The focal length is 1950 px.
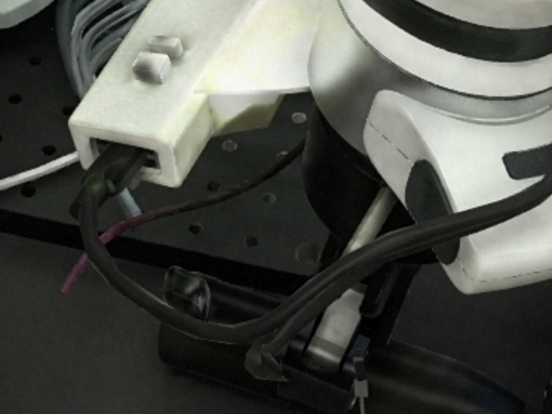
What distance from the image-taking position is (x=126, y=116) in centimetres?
63.0

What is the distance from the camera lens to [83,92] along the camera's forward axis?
2.913 feet

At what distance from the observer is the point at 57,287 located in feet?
2.806

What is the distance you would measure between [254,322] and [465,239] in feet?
0.248

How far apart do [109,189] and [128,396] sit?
0.214 meters

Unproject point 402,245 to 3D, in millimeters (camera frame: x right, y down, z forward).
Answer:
(36, 11, 560)

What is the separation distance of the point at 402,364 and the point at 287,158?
10.4 cm

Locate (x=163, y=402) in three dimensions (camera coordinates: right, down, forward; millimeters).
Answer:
(-46, 81, 816)

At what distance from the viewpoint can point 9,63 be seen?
3.020 ft

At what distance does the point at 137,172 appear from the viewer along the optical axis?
0.631 meters

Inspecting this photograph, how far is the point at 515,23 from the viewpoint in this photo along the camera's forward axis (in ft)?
1.901

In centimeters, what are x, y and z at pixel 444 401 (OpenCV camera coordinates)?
(6.7, 7.7, 77.2)

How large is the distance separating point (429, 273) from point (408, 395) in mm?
98

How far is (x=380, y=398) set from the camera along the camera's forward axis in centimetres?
77.8

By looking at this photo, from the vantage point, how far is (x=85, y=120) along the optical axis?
631 mm

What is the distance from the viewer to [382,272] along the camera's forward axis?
686 millimetres
